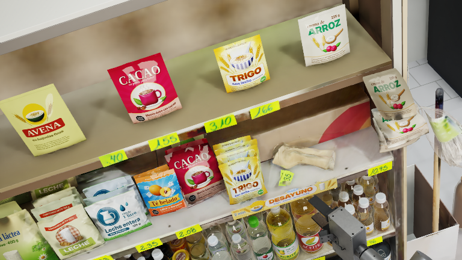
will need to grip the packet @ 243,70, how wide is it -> 0.11 metres
